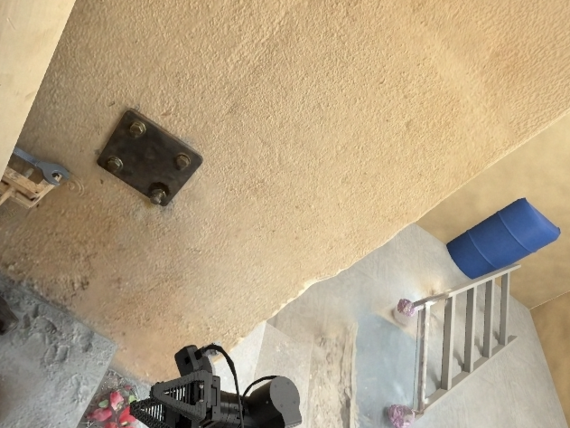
| distance from camera to the blue-grey wrench at <46, 172> | 64 centimetres |
| closest between the beige pipe bracket at <16, 185> and the spot at pixel <300, 355> | the beige pipe bracket at <16, 185> |
| distance camera to the ladder at <406, 308> | 209 centimetres |
| more remote of the black metal wall plate at <139, 166> and the red flower at <126, 418> | the red flower |
| depth of the spot at pixel <216, 259> | 75 centimetres |
| closer one (the spot at pixel <280, 259>, the spot at pixel <424, 100>) | the spot at pixel <424, 100> |
